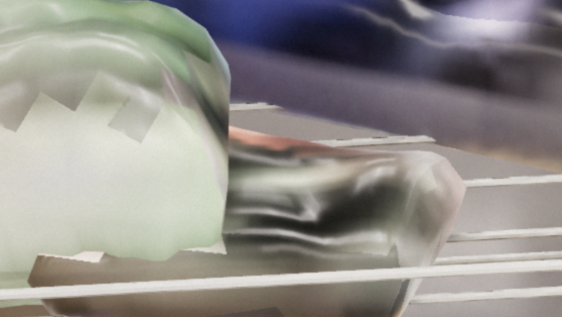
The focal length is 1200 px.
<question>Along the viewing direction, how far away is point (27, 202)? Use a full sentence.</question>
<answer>The depth of point (27, 202) is 26.0 centimetres.</answer>
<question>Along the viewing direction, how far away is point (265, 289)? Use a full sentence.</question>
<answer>The depth of point (265, 289) is 26.9 centimetres.</answer>
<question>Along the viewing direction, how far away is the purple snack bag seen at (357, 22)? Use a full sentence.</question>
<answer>The depth of the purple snack bag seen at (357, 22) is 31.6 centimetres.</answer>
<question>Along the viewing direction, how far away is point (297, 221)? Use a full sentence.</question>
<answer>The depth of point (297, 221) is 26.7 centimetres.</answer>
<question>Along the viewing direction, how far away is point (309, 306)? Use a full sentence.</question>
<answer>The depth of point (309, 306) is 27.3 centimetres.</answer>
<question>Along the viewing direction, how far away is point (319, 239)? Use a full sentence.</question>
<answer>The depth of point (319, 239) is 26.5 centimetres.</answer>
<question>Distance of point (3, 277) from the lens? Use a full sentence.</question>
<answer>The distance between the lens and point (3, 277) is 27.9 centimetres.</answer>
